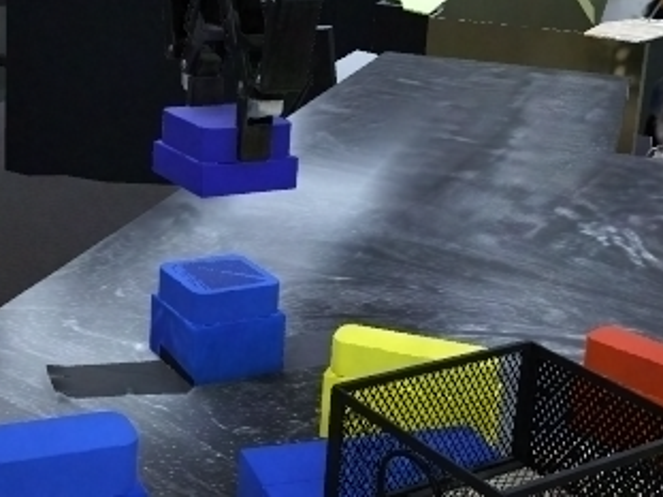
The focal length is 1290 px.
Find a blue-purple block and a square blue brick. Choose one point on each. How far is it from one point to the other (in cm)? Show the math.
Blue-purple block: at (209, 139), depth ~ 72.2 cm
Square blue brick: at (237, 316), depth ~ 78.5 cm
Gap across the image ~ 10.8 cm
Depth gap = 78.5 - 72.2 = 6.3 cm
Total distance = sqrt(gap across the image**2 + depth gap**2) = sqrt(10.8**2 + 6.3**2) = 12.5 cm
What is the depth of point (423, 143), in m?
1.431
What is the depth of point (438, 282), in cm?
99.4
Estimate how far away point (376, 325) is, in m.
0.899
